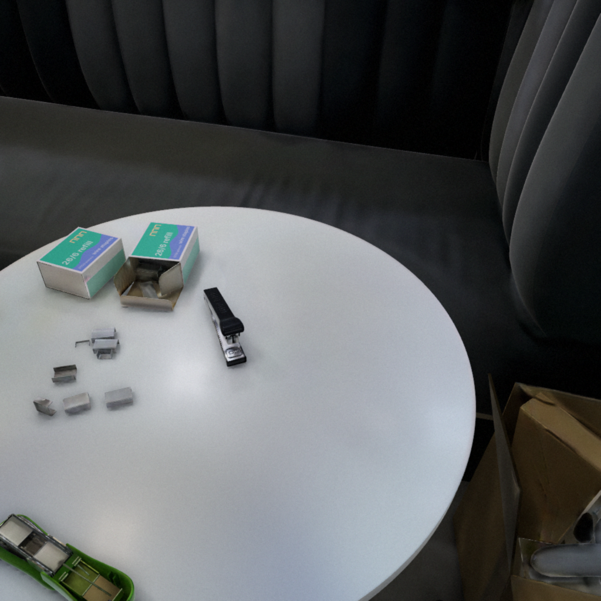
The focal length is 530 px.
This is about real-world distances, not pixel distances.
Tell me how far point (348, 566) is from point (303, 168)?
723 mm

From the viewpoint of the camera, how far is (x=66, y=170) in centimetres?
89.7

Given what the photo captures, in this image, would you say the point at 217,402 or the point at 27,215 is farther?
the point at 27,215

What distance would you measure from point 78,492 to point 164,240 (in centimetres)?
26.6

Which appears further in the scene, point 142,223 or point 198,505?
point 142,223

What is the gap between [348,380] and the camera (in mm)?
461

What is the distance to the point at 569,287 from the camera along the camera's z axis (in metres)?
0.63

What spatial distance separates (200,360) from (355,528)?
0.20 meters

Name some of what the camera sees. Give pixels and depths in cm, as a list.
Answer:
- open staple box (172, 243): 54.6 cm
- closed staple box (87, 261): 51.9 cm
- green stapler (114, 584): 32.4 cm
- black stapler (230, 339): 45.9 cm

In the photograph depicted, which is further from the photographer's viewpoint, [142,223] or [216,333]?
[142,223]

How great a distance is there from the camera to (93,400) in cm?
43.4

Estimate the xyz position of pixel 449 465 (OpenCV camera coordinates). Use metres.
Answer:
(0.114, 0.126, 0.401)

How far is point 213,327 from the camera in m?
0.50

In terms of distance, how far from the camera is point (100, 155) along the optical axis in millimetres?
941

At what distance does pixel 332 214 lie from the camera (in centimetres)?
83.3

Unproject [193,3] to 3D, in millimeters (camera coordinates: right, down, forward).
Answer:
(-186, -520, 923)

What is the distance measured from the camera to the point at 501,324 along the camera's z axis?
0.70 m

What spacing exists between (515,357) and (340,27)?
24.33 inches
